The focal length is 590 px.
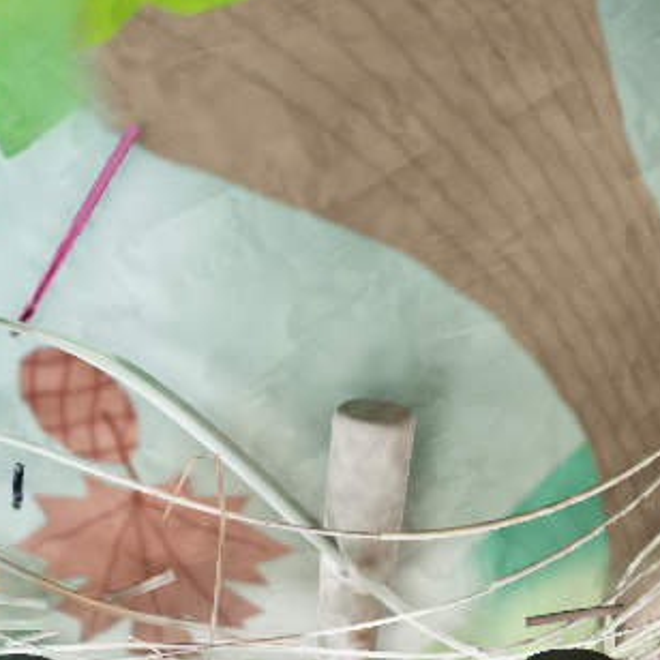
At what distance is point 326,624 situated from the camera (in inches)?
7.14

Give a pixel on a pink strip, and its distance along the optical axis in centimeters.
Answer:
(67,243), 17.4 centimeters

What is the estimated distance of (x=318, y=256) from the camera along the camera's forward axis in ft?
0.60

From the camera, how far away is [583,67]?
0.18 m

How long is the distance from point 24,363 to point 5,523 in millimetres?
63

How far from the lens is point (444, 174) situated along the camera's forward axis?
18.4 cm

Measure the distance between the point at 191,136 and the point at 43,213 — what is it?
0.05 metres

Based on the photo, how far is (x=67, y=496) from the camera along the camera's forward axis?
187 mm

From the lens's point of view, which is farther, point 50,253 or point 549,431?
point 549,431

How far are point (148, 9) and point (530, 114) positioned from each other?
13.1 centimetres

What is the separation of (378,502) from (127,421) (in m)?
0.09

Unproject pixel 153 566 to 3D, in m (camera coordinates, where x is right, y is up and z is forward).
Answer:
(-0.063, -0.085, 0.193)

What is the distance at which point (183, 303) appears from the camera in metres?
0.18

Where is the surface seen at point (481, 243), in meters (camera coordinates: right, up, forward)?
(0.049, 0.028, 0.188)

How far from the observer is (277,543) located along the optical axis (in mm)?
196

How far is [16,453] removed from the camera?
0.18 meters
